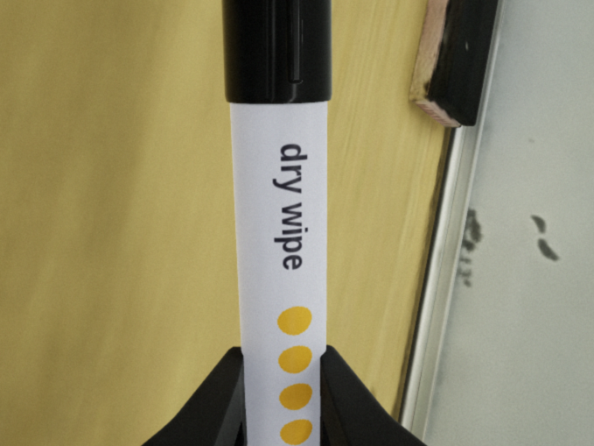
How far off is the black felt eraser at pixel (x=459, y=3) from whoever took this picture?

10.6 in.

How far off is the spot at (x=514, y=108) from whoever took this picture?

12.3 in.

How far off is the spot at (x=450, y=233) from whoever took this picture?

12.5 in.

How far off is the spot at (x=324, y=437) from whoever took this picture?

4.0 in.

